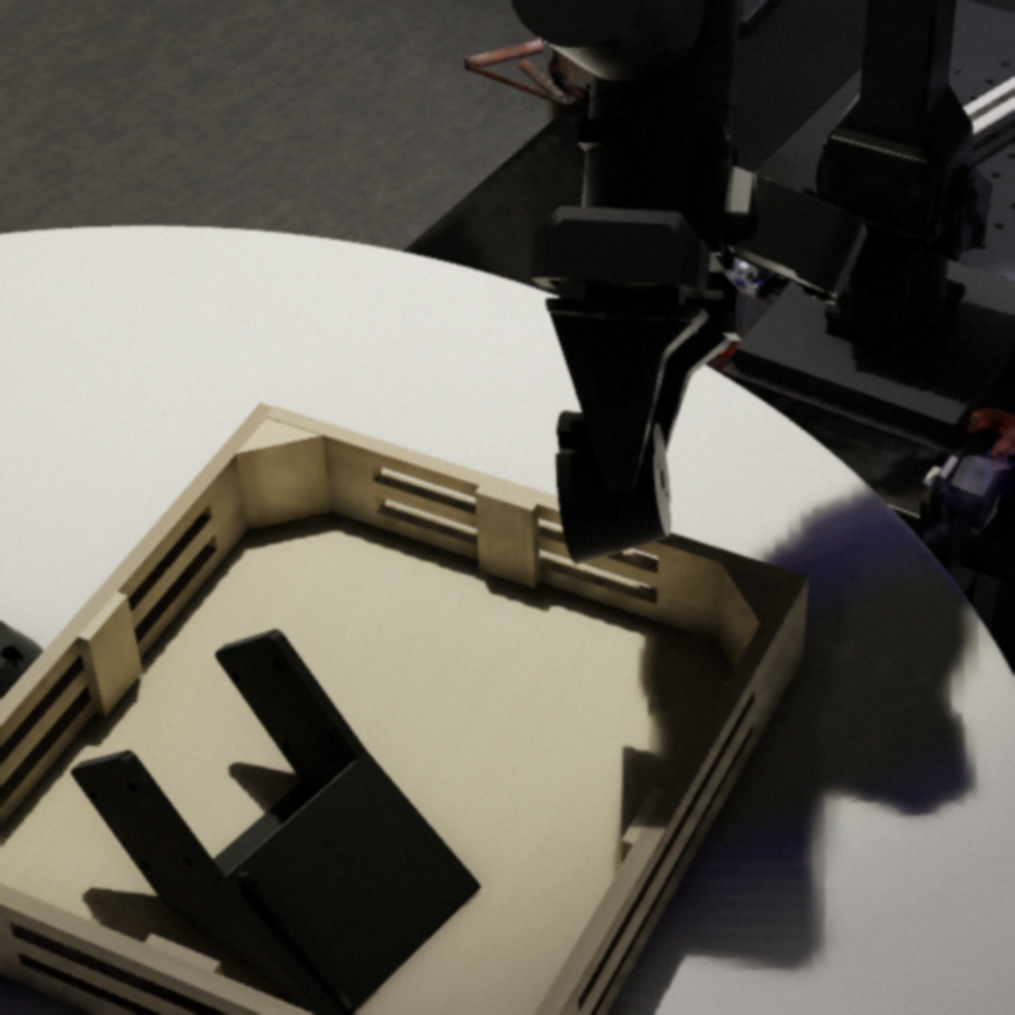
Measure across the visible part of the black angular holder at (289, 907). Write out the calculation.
Actual size ≈ 10.2 cm
Edges: (177, 915), (375, 760)
Size in the image = √((375 - 177)² + (915 - 760)²) = 251 px
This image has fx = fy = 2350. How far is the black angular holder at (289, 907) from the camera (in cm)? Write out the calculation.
Distance = focal length × actual size / size in the image = 2350 × 10.2 / 251 = 95.5 cm
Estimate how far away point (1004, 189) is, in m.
1.531
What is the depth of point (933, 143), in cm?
126.5
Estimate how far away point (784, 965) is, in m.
0.943
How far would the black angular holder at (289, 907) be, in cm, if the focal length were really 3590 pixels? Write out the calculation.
Distance = focal length × actual size / size in the image = 3590 × 10.2 / 251 = 145.9 cm
